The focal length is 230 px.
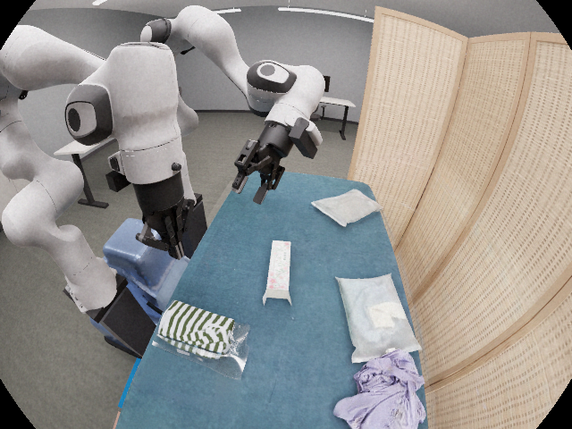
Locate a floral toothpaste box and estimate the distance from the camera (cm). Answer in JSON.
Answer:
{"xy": [278, 268], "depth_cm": 63.3}

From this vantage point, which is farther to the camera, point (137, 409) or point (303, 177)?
point (303, 177)

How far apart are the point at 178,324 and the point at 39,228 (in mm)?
394

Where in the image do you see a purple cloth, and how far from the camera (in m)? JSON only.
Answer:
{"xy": [383, 389], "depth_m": 0.356}

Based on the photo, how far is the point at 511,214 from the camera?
492 mm

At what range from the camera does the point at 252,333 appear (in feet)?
1.665

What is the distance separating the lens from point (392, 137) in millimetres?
1092

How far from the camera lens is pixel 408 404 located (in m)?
0.316

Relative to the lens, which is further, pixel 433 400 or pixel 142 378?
pixel 433 400

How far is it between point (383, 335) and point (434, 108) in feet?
3.671

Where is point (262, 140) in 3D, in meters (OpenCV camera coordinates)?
(-0.048, -0.150, 0.444)

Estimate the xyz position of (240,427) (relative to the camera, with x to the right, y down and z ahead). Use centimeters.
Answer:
(-9.3, 44.0, 31.5)

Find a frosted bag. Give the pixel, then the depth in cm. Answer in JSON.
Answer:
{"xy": [367, 331], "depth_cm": 48.8}

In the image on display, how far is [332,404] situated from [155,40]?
1007 mm

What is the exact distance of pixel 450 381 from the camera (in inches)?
21.67

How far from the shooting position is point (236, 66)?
0.520m

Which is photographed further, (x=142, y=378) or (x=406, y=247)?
(x=406, y=247)

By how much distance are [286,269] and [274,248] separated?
88 mm

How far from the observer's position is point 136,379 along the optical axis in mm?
352

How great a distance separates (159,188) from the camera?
264 millimetres
